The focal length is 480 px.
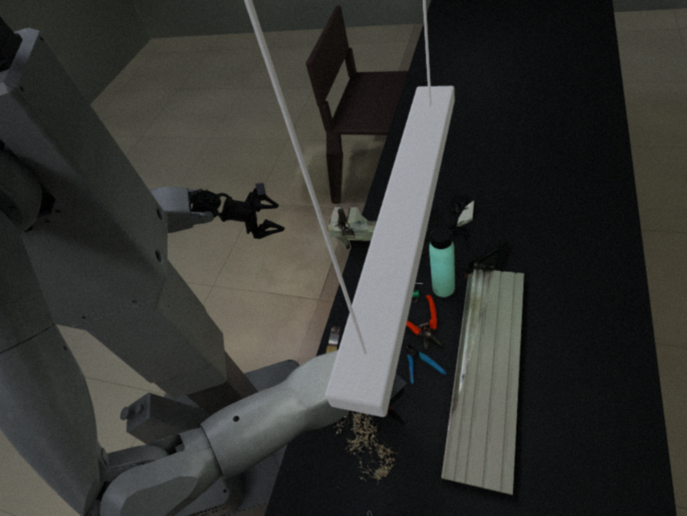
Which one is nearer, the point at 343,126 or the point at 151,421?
the point at 151,421

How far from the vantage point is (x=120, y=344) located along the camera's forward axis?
1038 millimetres

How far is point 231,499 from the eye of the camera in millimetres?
1541

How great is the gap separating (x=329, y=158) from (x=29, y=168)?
1901 millimetres

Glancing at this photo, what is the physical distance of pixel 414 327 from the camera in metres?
1.230

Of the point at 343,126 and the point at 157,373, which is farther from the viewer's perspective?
the point at 343,126

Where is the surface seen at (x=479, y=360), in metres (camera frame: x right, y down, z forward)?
(0.325, 0.244, 1.133)

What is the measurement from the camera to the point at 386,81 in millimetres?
2574

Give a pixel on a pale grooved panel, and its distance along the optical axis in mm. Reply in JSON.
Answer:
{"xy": [494, 334], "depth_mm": 1166}

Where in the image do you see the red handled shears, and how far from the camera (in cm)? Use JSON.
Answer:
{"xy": [432, 322], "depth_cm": 122.7}

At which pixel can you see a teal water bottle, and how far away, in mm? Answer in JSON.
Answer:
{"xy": [444, 260], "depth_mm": 1154}

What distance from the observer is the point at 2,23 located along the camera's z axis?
64.5 centimetres

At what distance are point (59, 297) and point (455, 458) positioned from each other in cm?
85.3

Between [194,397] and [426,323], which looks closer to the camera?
[426,323]

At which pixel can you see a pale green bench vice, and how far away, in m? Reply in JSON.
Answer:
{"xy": [365, 232], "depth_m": 1.396}

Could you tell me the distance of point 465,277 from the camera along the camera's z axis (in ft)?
4.278

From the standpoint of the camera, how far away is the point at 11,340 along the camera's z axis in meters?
0.598

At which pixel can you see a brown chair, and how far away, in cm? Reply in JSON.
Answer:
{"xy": [373, 114], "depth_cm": 242.5}

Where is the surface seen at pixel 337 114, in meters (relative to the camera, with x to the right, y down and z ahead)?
(-0.028, -0.745, 2.479)

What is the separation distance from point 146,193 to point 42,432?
0.485 m

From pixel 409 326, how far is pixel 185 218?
2.122ft

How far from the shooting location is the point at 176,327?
41.45 inches
